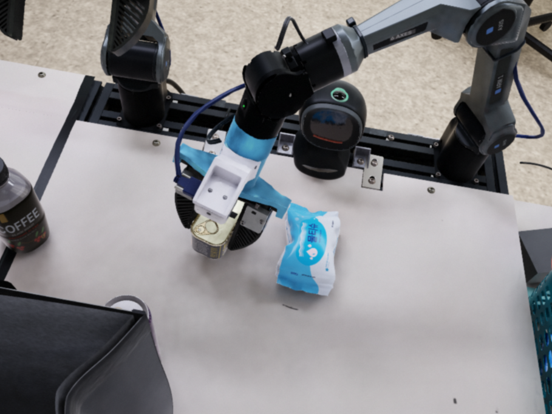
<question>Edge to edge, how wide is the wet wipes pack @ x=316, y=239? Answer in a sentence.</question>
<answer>It's about 2.8 in across.</answer>
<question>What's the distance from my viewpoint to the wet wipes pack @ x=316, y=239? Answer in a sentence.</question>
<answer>The camera is 29.9 in from the wet wipes pack @ x=316, y=239.</answer>
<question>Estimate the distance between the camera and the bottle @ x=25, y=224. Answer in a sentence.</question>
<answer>That's 27.6 in.</answer>
